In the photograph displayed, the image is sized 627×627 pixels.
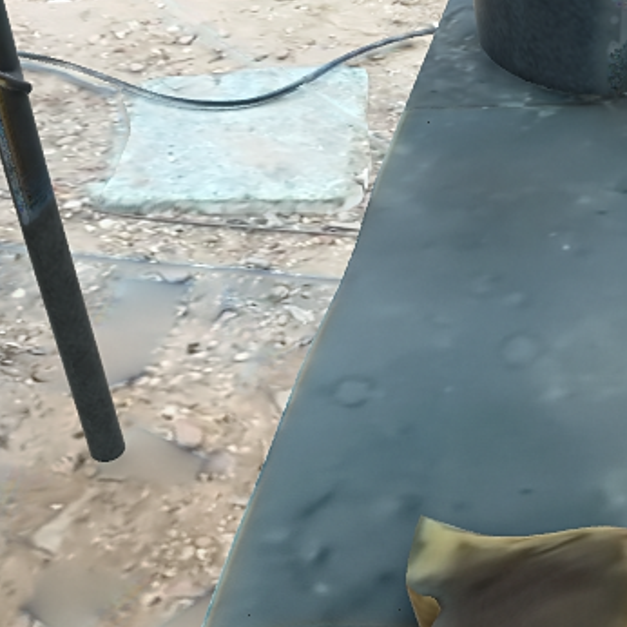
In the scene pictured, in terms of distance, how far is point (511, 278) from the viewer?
0.60 metres

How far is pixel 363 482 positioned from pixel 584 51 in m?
0.30

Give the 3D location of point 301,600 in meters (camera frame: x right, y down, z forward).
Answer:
(-0.004, 0.107, 0.480)

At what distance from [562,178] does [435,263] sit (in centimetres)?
9.4

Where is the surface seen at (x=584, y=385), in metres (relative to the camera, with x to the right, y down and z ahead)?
(0.118, 0.031, 0.545)

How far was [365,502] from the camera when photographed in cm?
51.1

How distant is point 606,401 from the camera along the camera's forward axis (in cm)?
53.6

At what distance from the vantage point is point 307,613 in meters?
0.48

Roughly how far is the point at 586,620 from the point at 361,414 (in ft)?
0.61

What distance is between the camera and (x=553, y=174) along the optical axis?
0.66 meters

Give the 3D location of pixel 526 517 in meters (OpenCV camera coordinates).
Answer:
(0.084, 0.080, 0.496)

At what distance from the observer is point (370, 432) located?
1.768 ft

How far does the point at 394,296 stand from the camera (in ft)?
1.97

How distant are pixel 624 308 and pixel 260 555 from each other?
0.20 metres

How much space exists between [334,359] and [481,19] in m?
0.27

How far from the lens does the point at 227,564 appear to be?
19.55 inches

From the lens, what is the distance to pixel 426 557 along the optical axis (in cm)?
43.2
